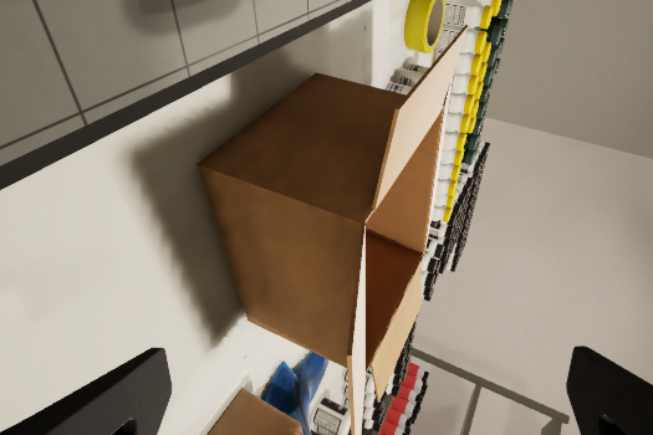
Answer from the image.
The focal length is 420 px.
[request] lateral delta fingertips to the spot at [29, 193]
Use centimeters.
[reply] 19.0 to the left
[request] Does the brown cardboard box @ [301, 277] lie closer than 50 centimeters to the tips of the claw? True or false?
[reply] true
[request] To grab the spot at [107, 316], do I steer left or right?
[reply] left
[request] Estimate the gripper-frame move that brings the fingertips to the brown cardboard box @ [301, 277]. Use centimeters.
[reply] 6.7 to the left / 13.7 down / 24.3 forward
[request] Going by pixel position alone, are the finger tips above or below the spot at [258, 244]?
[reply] below
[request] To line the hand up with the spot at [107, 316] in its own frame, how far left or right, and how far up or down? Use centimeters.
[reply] 19.4 to the left / 12.0 down
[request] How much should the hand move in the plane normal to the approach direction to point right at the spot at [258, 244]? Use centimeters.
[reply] 10.6 to the left / 10.8 down
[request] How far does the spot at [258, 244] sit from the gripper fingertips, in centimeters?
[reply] 29.4
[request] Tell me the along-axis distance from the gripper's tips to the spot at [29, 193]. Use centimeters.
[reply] 13.6
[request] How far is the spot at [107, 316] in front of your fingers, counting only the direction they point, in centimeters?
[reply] 17.3
